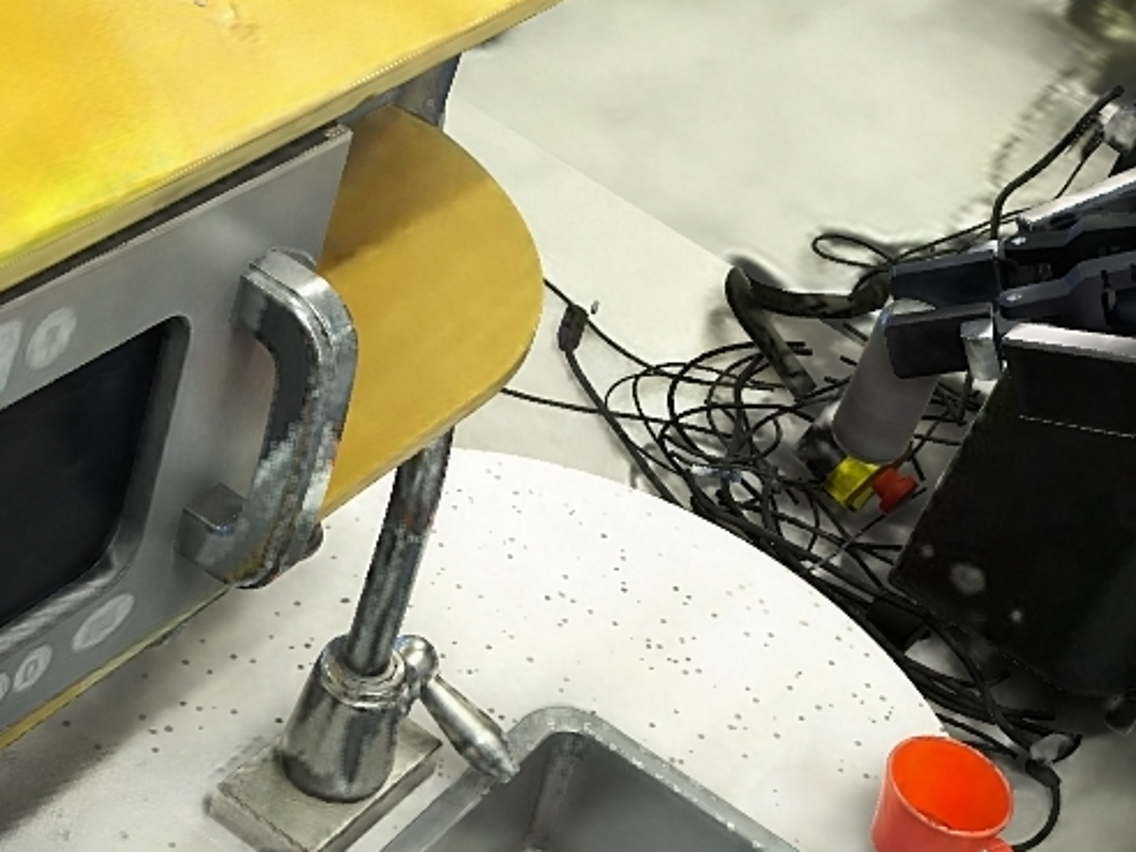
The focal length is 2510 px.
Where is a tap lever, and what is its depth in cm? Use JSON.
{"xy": [432, 689], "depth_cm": 104.5}
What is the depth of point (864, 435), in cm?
85.1
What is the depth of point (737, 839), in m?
1.081
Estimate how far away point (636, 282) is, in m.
2.458
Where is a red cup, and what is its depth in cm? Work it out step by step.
Position in the image: (929, 834)
Endpoints: (875, 811), (1013, 811)
Span in the image = 1013 − 875 = 138 px
Real span ≈ 5.9 cm
Distance from the camera = focal length × real span / span in the image = 2510 × 5.9 / 138 = 107.3 cm
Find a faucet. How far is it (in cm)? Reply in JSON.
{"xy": [405, 532], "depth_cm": 95.0}
